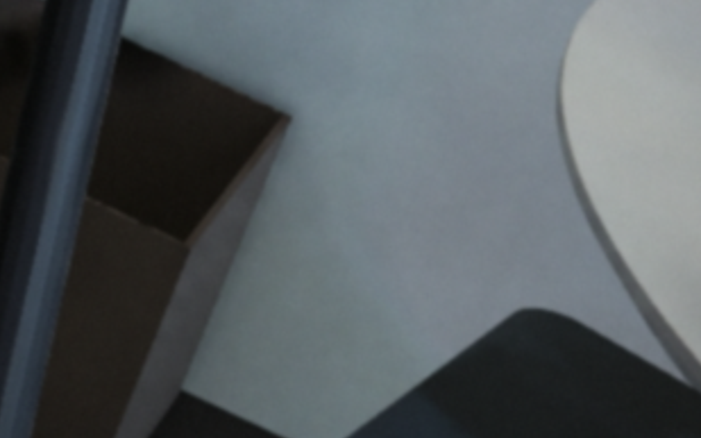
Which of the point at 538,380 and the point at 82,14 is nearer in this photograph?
the point at 82,14

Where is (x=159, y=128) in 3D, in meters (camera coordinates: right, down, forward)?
(-0.152, -0.072, 2.999)

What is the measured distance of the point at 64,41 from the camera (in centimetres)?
100.3

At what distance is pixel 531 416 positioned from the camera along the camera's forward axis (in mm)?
1420

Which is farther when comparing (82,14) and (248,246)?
(248,246)

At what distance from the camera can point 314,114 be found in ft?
9.78

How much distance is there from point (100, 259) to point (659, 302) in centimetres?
110.2

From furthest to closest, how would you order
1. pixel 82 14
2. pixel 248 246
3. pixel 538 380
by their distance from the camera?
pixel 248 246, pixel 538 380, pixel 82 14

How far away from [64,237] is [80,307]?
1.73m

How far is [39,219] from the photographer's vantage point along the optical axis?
3.303ft

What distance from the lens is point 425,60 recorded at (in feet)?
9.65

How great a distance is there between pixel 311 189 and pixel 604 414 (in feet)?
5.15

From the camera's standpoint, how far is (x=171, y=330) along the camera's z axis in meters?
2.81

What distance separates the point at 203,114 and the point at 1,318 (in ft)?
6.50

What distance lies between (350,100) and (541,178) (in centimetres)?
16.2

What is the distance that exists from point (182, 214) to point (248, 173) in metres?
0.18

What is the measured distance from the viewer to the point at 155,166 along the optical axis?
3012 millimetres

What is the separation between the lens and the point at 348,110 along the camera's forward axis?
2.97 m

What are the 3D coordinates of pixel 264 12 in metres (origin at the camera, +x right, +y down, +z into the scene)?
(-0.068, -0.162, 2.960)

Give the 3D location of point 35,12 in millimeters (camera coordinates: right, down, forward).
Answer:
(-250, -164, 2989)

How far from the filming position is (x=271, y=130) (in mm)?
2978

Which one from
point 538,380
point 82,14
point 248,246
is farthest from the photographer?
point 248,246
